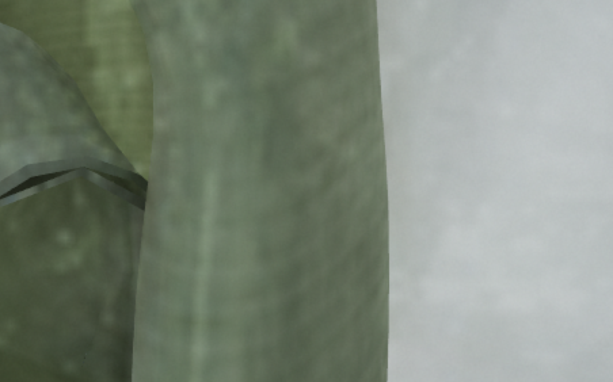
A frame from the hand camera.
- Which one is farther, camera-wise: the surface at (x=247, y=365) or the surface at (x=110, y=92)?
- the surface at (x=110, y=92)
- Which one is farther, camera-wise: the surface at (x=210, y=279) or the surface at (x=452, y=6)?
- the surface at (x=452, y=6)
- How far back from the lens is the surface at (x=71, y=37)? Round it.
- 22 cm
- Does the surface at (x=404, y=272) fall at a range of less than 60 cm from the camera?
- yes
- At what distance from the camera does the surface at (x=431, y=367) appear? Round it.
- 25 cm
- Determine the distance from the surface at (x=404, y=272) to the surface at (x=247, y=365). Round it.
- 15 cm
